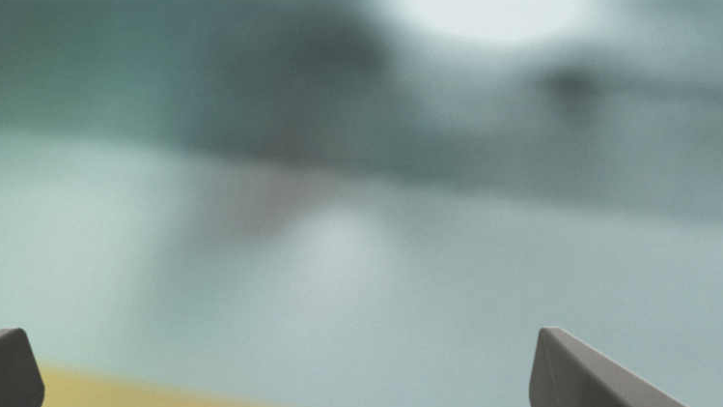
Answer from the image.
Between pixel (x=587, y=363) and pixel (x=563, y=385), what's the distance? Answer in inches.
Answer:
0.3 inches
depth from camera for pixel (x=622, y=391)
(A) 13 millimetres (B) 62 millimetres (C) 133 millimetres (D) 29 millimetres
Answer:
B
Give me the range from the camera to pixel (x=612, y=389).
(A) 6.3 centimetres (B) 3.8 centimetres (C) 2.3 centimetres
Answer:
A
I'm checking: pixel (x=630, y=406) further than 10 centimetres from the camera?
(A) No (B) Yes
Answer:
A
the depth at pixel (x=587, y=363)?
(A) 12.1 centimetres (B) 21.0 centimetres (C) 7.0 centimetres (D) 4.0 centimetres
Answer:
C
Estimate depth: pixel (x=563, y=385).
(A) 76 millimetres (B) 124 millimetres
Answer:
A
